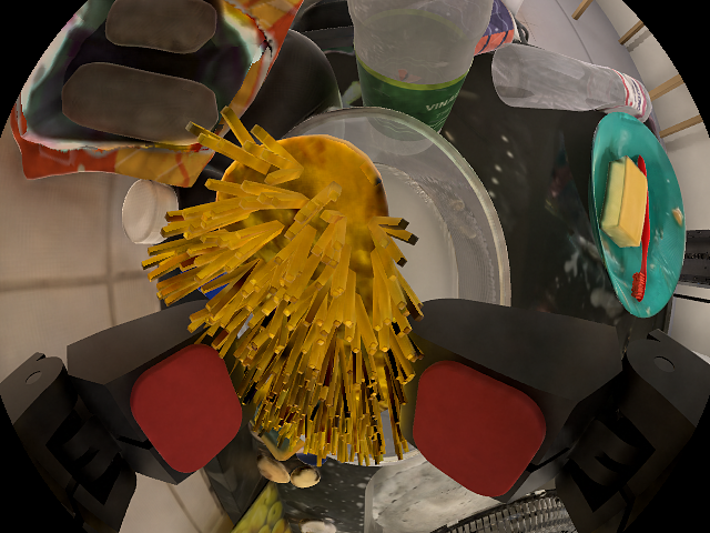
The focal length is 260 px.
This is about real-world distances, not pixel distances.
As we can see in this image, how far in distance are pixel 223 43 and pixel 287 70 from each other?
41 millimetres

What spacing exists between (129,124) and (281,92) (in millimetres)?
79

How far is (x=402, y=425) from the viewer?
0.066 m

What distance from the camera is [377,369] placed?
91 mm

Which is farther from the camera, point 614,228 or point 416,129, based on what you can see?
point 614,228

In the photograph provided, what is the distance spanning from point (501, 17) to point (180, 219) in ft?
0.858

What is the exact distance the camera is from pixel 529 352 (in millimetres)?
41

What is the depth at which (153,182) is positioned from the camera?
0.291ft

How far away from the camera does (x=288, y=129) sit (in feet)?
0.413

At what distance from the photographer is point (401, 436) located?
0.258 ft

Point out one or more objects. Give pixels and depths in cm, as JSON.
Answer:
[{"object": "clear bottle", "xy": [538, 84], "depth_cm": 13.8}, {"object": "yellow rectangular block", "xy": [622, 179], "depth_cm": 14.8}, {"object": "yellow scrub brush", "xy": [333, 270], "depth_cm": 5.2}]

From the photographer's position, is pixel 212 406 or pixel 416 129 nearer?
pixel 212 406

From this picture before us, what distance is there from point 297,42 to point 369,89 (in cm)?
5.5

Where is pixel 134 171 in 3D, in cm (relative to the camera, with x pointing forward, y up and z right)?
(8.2, 4.3, -9.9)

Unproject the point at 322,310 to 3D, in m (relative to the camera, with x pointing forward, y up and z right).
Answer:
(0.054, -0.009, -0.007)

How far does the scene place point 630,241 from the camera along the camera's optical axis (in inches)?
5.96

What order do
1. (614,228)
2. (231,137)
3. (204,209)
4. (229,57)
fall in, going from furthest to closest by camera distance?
1. (614,228)
2. (231,137)
3. (229,57)
4. (204,209)

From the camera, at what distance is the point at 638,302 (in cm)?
15.3
